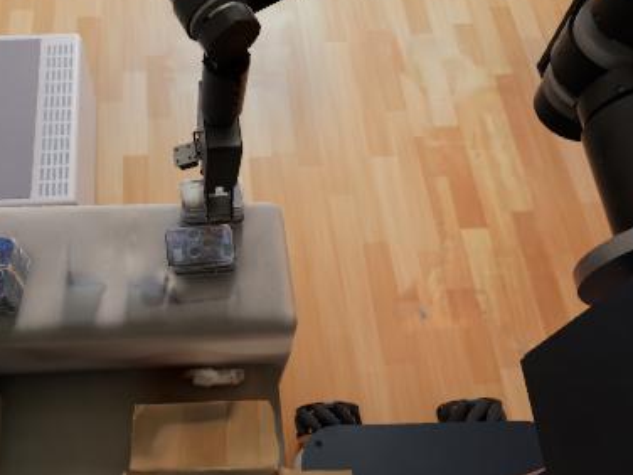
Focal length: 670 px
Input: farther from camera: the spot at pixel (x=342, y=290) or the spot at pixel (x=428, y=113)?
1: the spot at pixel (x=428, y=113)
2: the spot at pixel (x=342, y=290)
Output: 1
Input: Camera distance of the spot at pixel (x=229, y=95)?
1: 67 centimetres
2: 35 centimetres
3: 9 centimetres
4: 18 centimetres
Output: 1
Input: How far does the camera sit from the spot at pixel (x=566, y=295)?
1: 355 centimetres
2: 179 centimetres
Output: 2
